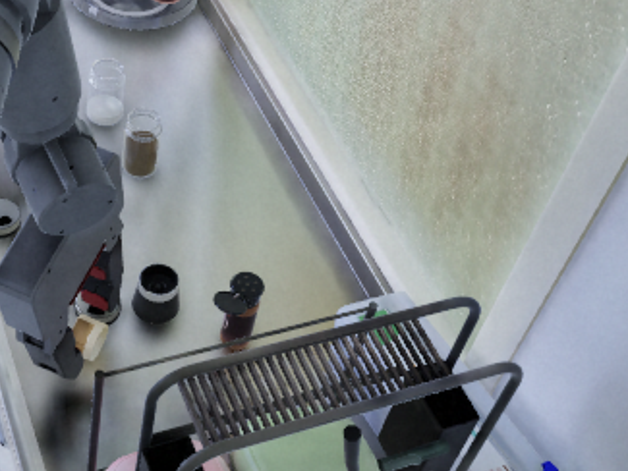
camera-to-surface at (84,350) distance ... 1.2 m.
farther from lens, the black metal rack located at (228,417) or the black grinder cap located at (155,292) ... The black grinder cap.
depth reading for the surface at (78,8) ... 1.7 m.
